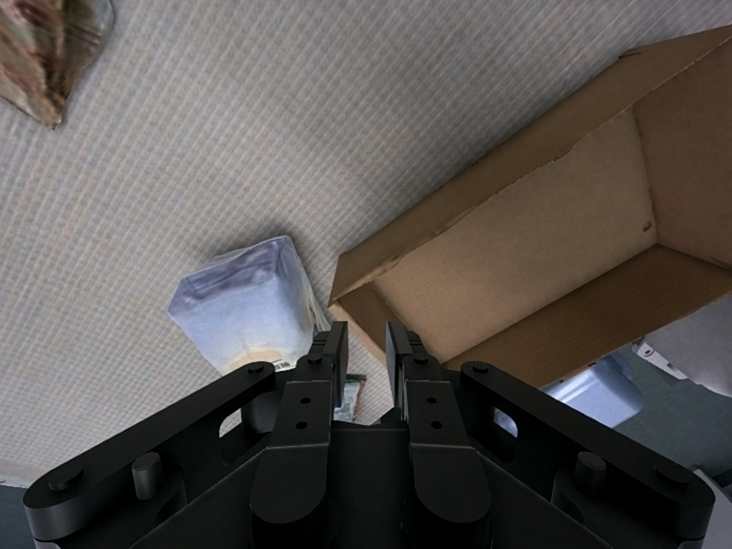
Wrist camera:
Measured from the camera, the spot at (533, 111) is 322 millimeters away.
Measured from the camera, the spot at (498, 371) is 102 millimeters away.
The camera's distance to the spot at (147, 347) comes out to 420 millimeters.
Along the camera's viewing axis, the spot at (420, 292) is 419 millimeters out.
From where the picture was taken, the spot at (512, 349) is about 443 millimeters away.
The camera sees the spot at (579, 428) at a depth of 76 millimeters.
The spot at (286, 321) and the spot at (579, 428) are 259 millimeters apart.
The Euclidean distance from the spot at (147, 347) to the spot at (498, 371) measures 461 millimeters.
